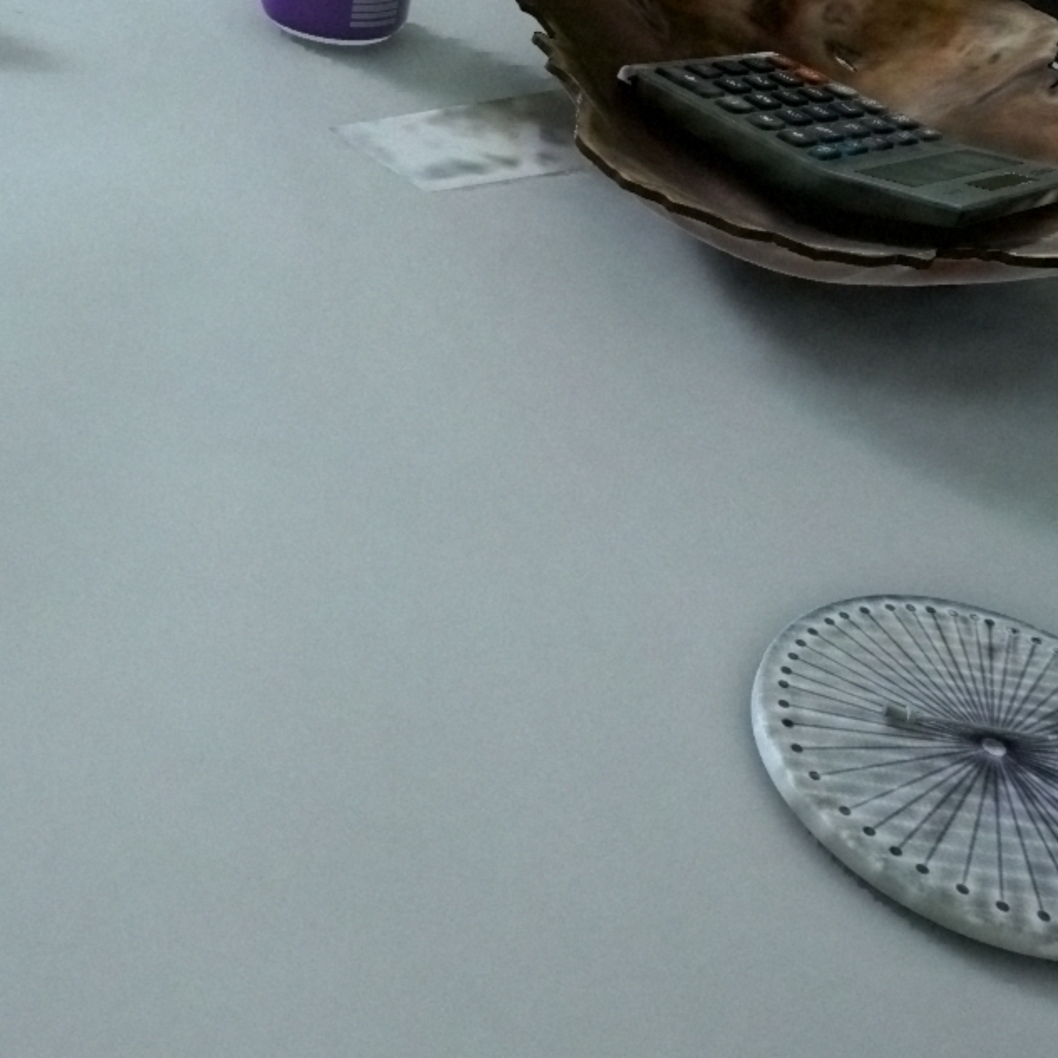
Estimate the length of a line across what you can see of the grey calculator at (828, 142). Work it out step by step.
Actual size ≈ 14.4 cm
Opposite edges: (628, 65), (1012, 214)
Size in the image = √((1012 − 628)² + (214 − 65)²) = 412 px
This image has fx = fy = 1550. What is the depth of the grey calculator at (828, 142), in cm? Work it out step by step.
Distance = focal length × actual size ÷ size in the image = 1550 × 14.4 ÷ 412 = 54.2 cm
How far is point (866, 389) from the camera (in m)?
0.479
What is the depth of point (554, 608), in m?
0.374
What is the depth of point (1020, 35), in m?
0.640
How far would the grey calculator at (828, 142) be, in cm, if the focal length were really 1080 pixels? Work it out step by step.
Distance = focal length × actual size ÷ size in the image = 1080 × 14.4 ÷ 412 = 37.7 cm
